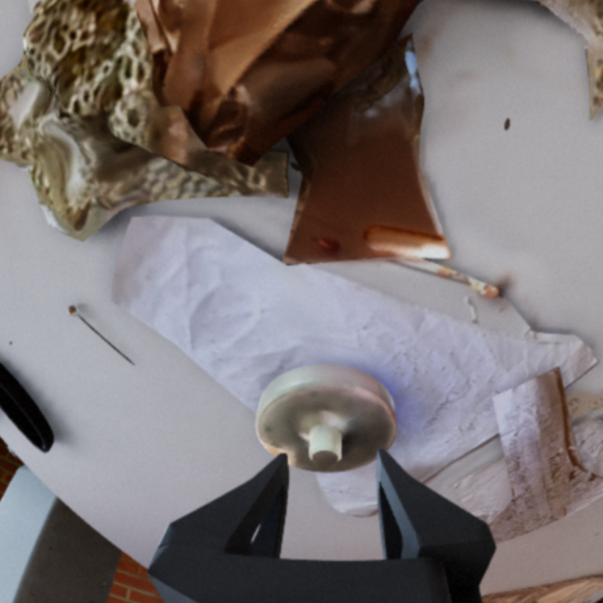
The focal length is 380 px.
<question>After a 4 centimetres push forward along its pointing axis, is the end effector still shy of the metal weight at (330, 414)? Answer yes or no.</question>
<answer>no</answer>
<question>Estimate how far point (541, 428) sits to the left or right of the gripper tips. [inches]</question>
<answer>Something like 4.8 inches to the right.</answer>
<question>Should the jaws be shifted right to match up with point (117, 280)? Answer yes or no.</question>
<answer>no</answer>
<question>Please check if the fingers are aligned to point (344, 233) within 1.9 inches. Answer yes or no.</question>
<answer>no</answer>
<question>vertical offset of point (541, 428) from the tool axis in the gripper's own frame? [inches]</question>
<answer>Shift 0.6 inches down.</answer>
